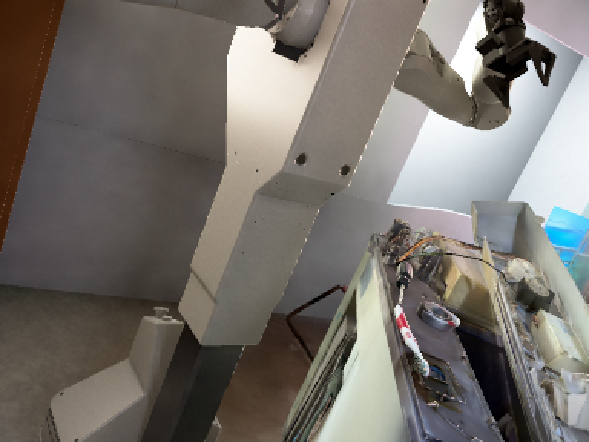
The nearer to the camera, of point [358, 22] and point [393, 415], is point [393, 415].
The camera is separated from point [2, 8] by 1.77 m.
Between point [184, 56] and point [197, 409], the greater distance from the camera belongs to point [184, 56].
How much farther point [52, 436] is than point [399, 409] from the camera: 0.91 m.
Between point [52, 436] and point [399, 409], the distance is 1.24 m.
